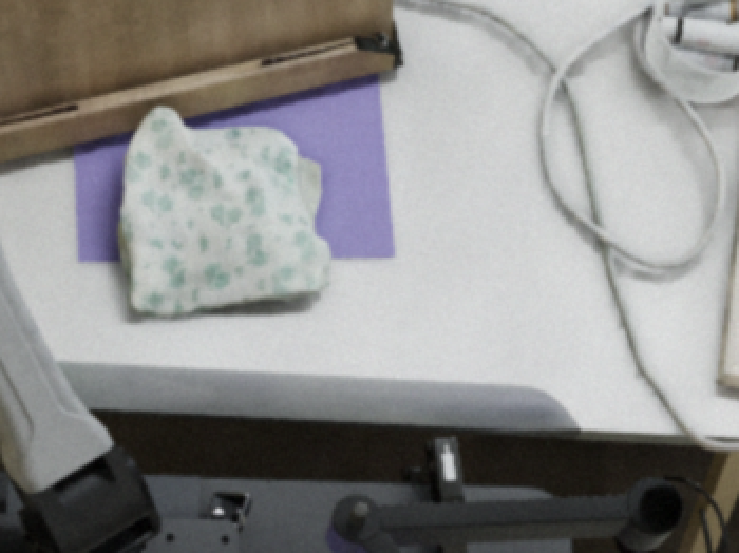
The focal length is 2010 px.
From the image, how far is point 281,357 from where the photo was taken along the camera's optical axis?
5.319 feet

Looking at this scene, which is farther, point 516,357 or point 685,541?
point 685,541

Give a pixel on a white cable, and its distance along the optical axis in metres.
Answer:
(613, 281), 1.672 metres

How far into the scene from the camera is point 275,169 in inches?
65.41

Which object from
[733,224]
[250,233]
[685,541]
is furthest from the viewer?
[685,541]

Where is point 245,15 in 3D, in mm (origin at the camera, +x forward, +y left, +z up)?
(1640, 100, 212)

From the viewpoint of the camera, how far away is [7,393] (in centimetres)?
130.8

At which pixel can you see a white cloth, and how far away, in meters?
(172, 229), 1.609 meters

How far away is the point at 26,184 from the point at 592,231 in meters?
0.469

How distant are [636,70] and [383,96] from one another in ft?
0.749

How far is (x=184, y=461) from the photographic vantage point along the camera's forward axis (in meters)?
2.327

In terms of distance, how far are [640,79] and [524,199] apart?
163 millimetres

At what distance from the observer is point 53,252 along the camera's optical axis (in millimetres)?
1633

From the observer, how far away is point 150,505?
139.1cm

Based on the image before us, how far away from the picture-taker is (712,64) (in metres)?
1.723

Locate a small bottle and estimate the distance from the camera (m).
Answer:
(708,32), 1.708 m

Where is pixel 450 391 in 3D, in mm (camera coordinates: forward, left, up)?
(1628, -66, -93)

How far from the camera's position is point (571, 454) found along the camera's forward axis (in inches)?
93.91

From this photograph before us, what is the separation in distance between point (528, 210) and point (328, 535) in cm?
42.5
